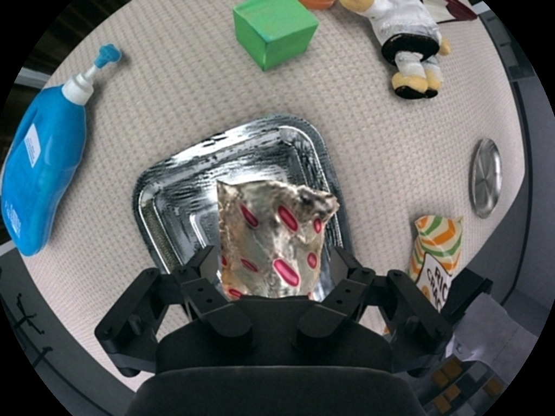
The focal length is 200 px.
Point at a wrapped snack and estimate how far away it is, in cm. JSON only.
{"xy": [271, 235], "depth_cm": 14.2}
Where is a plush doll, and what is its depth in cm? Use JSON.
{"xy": [419, 73], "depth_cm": 12.7}
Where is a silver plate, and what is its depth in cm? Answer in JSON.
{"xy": [484, 184], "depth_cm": 21.5}
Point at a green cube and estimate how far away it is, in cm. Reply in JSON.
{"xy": [262, 28], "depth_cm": 10.3}
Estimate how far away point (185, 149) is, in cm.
14.9
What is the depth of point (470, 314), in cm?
24.8
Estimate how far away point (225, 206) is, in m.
0.14
